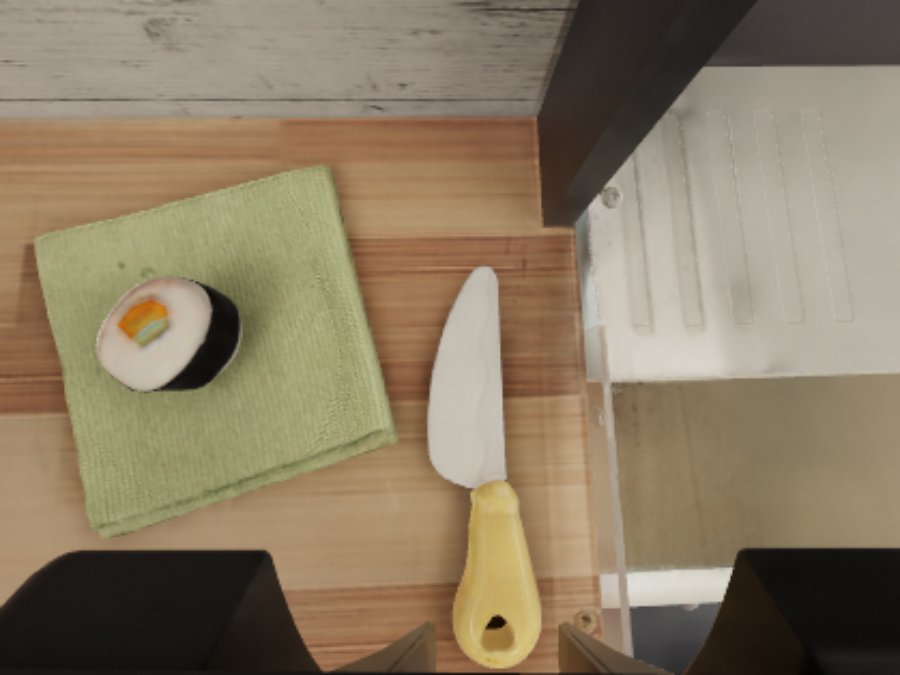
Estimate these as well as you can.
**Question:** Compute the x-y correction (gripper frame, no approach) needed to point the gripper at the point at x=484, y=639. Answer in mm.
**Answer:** 3 to the left / 31 down

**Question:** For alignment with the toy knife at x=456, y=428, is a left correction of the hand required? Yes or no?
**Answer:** yes

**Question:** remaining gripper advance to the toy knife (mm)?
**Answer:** 58

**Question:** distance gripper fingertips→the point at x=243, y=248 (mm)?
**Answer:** 146

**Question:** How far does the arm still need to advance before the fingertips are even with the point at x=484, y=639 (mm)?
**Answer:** 24

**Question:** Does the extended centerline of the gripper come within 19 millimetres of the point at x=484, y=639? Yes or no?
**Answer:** no

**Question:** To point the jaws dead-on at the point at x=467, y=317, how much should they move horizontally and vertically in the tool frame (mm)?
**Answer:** 10 to the left / 55 up

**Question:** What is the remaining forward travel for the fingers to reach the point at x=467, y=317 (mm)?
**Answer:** 80

